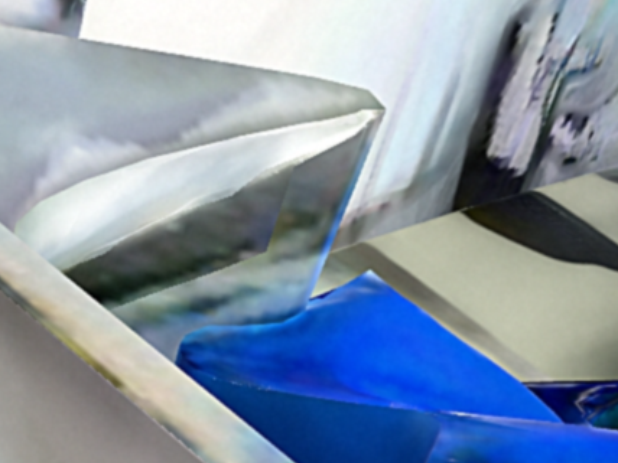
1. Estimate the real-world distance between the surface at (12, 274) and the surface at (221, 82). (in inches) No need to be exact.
3
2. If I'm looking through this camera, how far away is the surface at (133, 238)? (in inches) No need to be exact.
12
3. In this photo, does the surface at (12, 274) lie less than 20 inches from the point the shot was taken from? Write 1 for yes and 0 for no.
1
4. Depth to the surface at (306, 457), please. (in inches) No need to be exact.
11
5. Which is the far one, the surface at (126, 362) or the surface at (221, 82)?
surface at (221, 82)
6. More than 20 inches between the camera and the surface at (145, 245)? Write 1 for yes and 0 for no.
0
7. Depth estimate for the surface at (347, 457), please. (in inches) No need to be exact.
11
